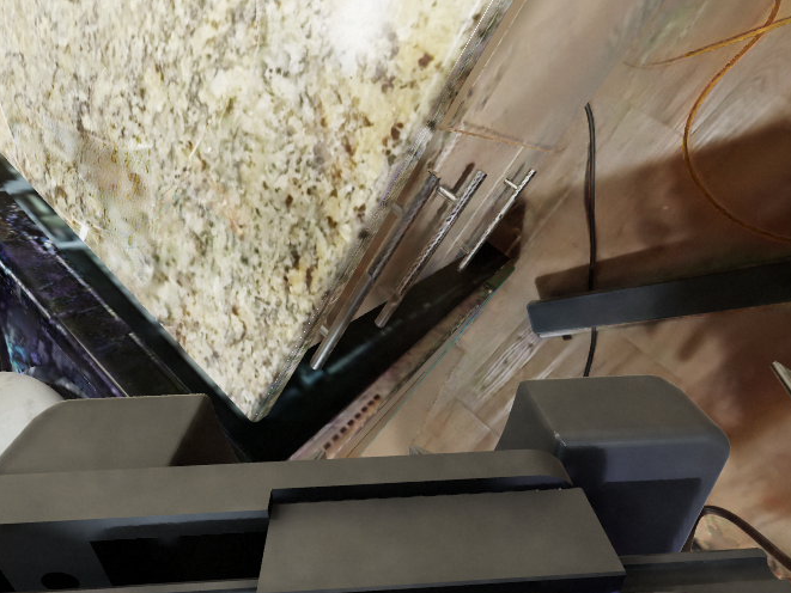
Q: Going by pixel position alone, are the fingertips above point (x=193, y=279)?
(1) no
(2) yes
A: 1
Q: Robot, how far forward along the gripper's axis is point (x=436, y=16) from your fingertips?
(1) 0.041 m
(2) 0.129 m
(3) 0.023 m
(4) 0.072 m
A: 2
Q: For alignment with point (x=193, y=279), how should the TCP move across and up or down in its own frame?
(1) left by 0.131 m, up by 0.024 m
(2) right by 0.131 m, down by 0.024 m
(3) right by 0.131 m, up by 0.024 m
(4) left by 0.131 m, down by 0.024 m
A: 4
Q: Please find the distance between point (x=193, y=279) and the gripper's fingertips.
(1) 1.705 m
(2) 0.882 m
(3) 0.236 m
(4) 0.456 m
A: 3
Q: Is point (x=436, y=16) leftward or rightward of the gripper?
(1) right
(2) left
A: 1
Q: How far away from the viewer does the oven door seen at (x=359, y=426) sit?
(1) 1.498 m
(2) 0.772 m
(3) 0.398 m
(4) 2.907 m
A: 3
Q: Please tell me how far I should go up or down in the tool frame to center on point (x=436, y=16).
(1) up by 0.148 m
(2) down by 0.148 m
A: 1
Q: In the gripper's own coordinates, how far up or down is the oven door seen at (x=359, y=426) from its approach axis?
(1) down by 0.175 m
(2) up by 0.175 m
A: 1
